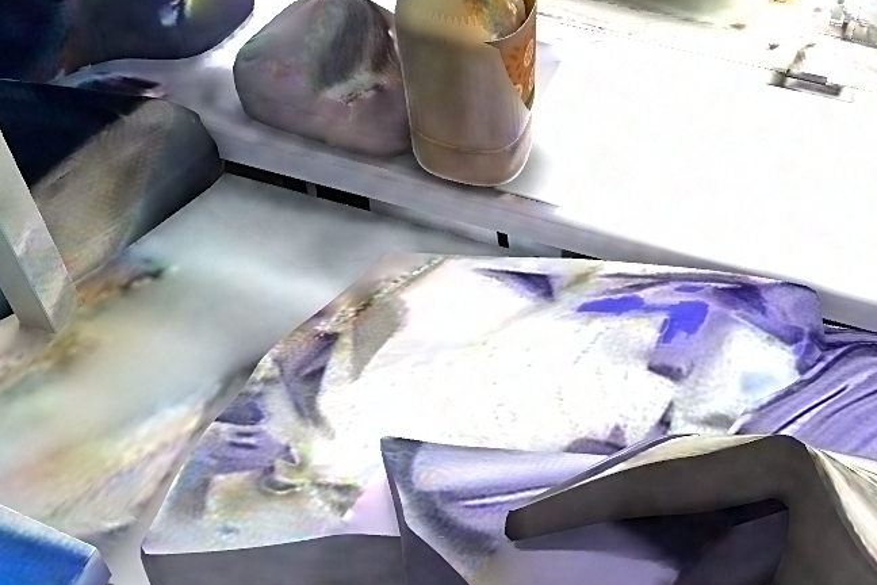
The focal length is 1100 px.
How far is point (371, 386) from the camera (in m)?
0.717
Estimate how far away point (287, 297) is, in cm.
82.9
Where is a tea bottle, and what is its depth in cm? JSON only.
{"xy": [482, 68], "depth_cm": 74.1}
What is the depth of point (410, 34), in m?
0.736
